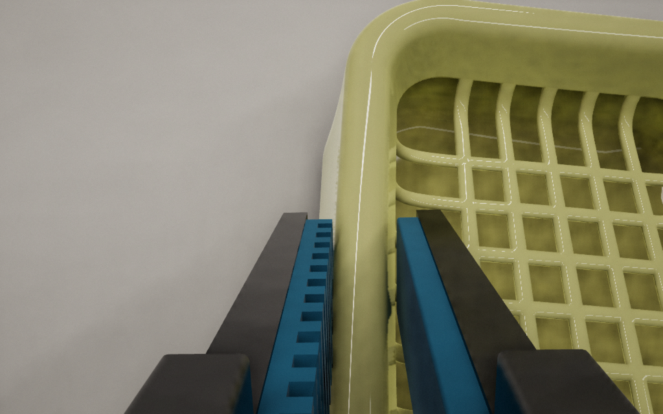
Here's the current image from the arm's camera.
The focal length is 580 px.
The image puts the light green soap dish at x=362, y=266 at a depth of 8 centimeters.
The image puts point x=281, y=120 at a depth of 14 centimeters.
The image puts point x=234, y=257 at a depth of 12 centimeters.
